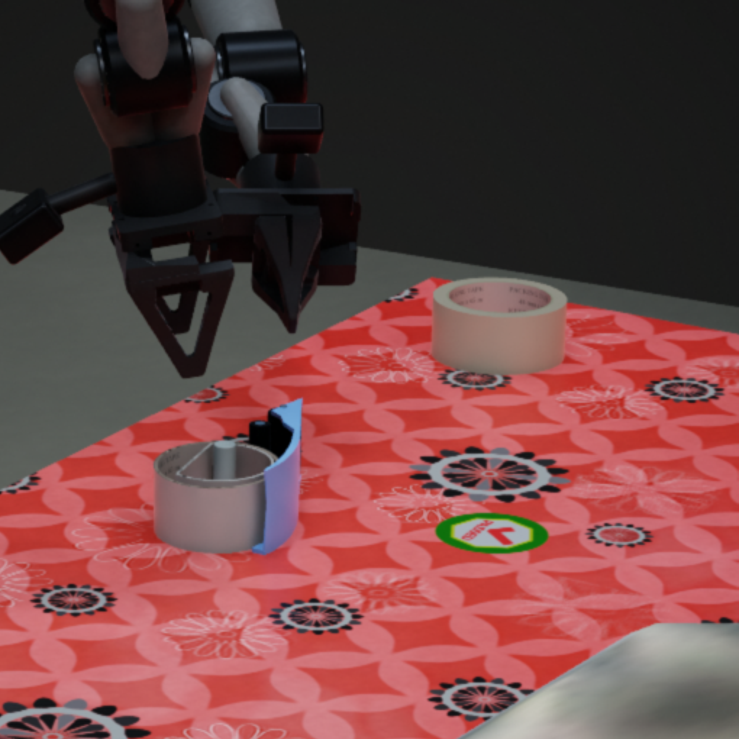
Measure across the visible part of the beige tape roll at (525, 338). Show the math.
Real size ≈ 10.1 cm
Edge pixels: (431, 326), (566, 326)
Size in pixels = 566 − 431 = 135 px
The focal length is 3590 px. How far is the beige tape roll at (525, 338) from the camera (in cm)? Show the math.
Depth = focal length × real size ÷ size in pixels = 3590 × 10.1 ÷ 135 = 268.6 cm
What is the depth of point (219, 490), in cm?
229.2
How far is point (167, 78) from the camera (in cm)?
218.1
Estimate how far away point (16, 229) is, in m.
2.238
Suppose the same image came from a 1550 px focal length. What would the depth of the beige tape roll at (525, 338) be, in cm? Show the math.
Depth = focal length × real size ÷ size in pixels = 1550 × 10.1 ÷ 135 = 116.0 cm
